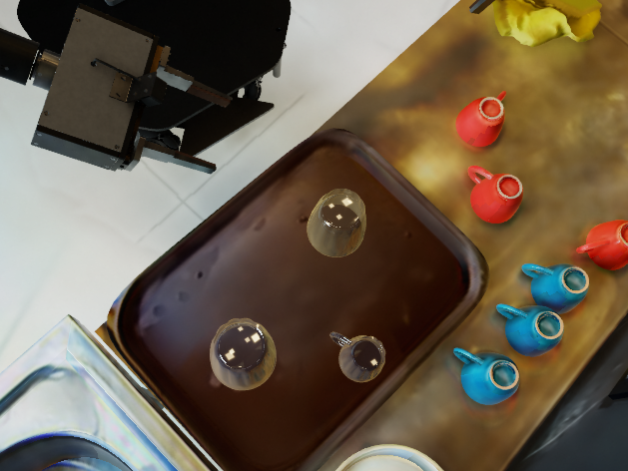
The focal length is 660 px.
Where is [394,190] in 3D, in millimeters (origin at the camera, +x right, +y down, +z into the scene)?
(106, -60, 861)

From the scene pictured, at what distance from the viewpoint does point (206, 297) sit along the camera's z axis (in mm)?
808

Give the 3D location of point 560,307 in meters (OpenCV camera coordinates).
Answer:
(0.307, 0.090, 0.816)

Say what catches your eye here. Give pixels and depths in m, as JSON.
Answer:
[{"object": "clear drinking glass", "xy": [343, 235], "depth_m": 0.772}]

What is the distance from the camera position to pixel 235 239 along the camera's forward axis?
83.2cm

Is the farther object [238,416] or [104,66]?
[238,416]

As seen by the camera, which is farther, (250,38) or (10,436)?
(250,38)

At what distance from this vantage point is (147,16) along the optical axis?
143.1 cm

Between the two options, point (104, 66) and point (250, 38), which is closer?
point (104, 66)

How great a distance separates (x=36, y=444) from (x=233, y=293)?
273 millimetres

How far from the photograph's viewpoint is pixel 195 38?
142.4 centimetres

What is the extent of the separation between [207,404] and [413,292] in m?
0.284

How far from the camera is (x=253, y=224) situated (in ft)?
2.755

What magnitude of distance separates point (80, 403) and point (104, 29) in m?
0.412

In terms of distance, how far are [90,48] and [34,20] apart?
2.946 feet

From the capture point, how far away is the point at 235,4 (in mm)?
1456

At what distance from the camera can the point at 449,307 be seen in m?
0.823

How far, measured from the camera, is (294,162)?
855 millimetres
